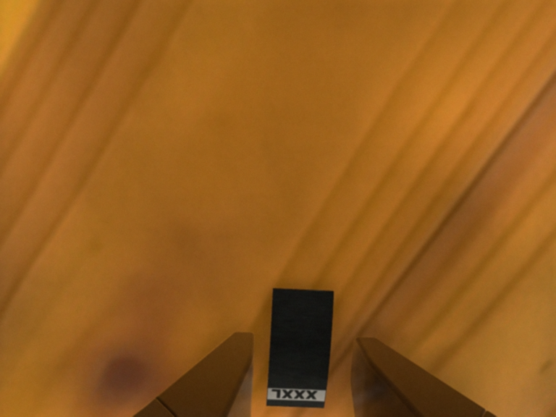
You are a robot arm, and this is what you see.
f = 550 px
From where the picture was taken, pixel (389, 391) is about 0.083 m away.
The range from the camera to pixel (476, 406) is 0.076 m.
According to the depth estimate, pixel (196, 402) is 0.073 m from the camera.
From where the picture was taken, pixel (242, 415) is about 0.086 m away.
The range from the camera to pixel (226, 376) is 0.083 m.
